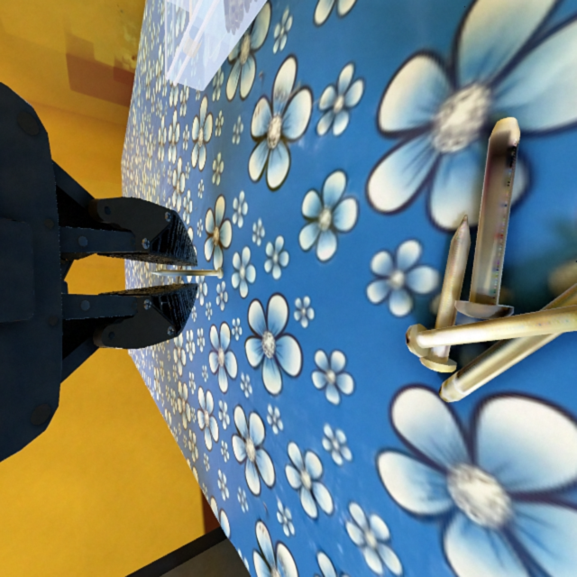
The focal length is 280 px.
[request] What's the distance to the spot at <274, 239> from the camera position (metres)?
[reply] It's about 0.153 metres away.
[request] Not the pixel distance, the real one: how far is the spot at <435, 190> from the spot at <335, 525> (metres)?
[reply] Close to 0.137 metres.
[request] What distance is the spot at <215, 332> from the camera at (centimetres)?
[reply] Roughly 23.7 centimetres.
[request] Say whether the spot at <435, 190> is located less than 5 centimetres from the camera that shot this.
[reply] no
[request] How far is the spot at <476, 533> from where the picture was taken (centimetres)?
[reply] 7.4 centimetres from the camera.
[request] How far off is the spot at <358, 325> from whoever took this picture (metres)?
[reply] It's roughly 0.105 metres from the lens.
